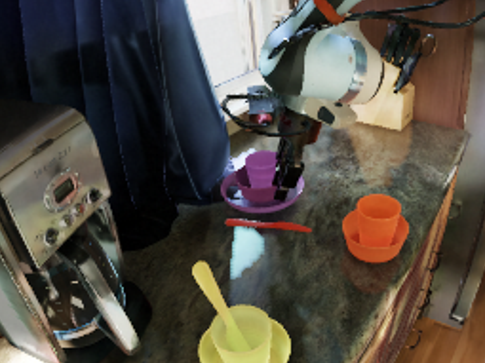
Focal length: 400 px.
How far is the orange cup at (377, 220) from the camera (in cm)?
67.7
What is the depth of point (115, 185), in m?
0.761
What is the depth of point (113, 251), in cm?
58.0
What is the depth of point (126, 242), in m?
0.744
